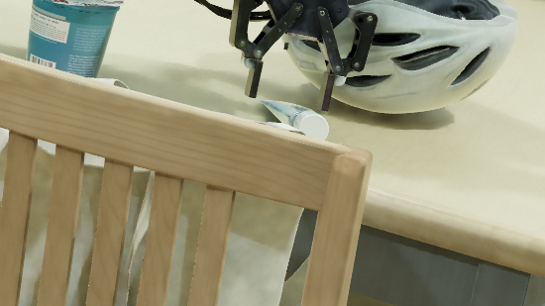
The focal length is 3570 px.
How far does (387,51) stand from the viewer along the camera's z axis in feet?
11.656

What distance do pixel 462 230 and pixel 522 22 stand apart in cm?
100.9

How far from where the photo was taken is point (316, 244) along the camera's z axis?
3.069 metres

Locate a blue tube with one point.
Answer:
(281, 112)

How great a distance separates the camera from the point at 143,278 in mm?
3119

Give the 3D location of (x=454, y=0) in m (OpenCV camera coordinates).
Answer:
(0.189, -0.158, 3.719)

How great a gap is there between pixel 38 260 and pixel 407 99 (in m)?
0.528

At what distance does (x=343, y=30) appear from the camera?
356.9 cm

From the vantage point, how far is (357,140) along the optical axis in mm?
3510

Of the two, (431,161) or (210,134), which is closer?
(210,134)

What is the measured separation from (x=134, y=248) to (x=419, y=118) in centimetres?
62.7

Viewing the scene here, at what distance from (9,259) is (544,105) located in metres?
0.877

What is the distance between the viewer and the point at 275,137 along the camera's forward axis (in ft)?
9.963

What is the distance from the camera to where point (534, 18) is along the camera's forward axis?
4.310m

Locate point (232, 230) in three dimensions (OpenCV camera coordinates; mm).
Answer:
(-36, 68, 3163)

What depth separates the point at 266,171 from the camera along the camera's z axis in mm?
3049
